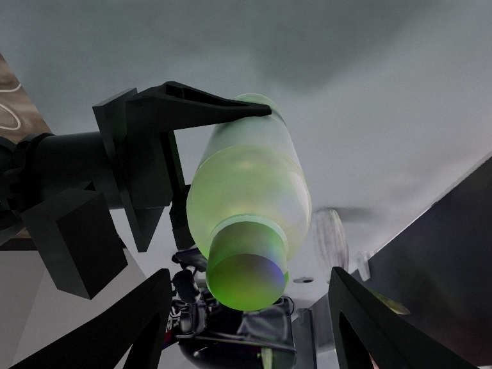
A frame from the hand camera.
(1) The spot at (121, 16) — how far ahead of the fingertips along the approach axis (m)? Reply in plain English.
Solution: The along-axis distance from the fingertips to the spot at (121, 16) works out to 0.219 meters.
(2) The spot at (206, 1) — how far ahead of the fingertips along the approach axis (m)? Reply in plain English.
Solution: The along-axis distance from the fingertips to the spot at (206, 1) works out to 0.218 meters.
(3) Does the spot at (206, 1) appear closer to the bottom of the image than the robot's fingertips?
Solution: No.
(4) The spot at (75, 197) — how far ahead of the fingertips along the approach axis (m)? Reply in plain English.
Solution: The along-axis distance from the fingertips to the spot at (75, 197) works out to 0.030 meters.
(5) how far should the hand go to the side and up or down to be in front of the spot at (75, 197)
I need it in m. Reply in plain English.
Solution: Getting the TCP in line with the spot at (75, 197) takes 0.078 meters to the left and 0.016 meters up.
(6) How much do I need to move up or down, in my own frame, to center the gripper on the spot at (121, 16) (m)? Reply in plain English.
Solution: Looking through the wrist camera, the vertical separation between the gripper's forward line and the spot at (121, 16) is 0.093 meters up.
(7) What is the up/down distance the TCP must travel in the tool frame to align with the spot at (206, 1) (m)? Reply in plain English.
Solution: In the wrist view, the vertical jog that puts the tool tip in line with the spot at (206, 1) is 0.104 meters up.
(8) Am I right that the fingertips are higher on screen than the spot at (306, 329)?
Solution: Yes.
